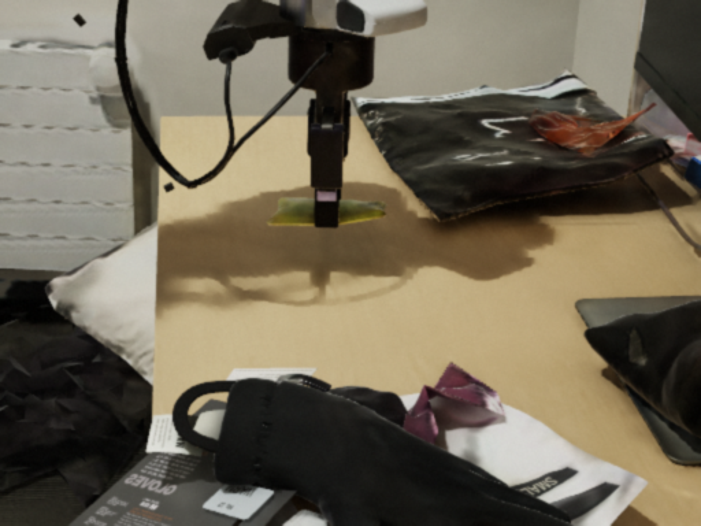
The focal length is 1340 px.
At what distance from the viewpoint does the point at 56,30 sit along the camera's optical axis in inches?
99.01

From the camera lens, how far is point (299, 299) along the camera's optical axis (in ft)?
3.669

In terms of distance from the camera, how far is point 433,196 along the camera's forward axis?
130.6 centimetres

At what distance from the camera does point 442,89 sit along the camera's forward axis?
2.658 metres

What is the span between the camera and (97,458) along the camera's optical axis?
2.267 m

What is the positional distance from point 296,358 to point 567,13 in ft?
5.779

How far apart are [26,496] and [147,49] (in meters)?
0.887

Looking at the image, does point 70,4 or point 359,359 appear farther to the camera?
point 70,4

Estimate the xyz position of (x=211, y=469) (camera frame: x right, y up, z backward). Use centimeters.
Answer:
(-8.8, -13.0, -84.5)

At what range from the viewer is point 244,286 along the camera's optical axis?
1.136m

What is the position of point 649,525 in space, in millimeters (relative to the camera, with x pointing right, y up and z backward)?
(188, -165, -841)

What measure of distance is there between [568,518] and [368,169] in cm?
66.3

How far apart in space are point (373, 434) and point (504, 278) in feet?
1.263

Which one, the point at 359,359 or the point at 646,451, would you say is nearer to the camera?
the point at 646,451

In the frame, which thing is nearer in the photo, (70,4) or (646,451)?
(646,451)

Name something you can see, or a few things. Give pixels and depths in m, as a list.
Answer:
- orange plastic bag (596, 136): 1.403 m
- black glove (284, 422): 0.825 m
- yellow packet (300, 214): 1.186 m
- dark purple cloth (485, 396): 0.940 m
- black plastic bag (496, 152): 1.397 m

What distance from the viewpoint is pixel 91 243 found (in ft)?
8.588

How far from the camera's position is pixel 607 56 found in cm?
245.8
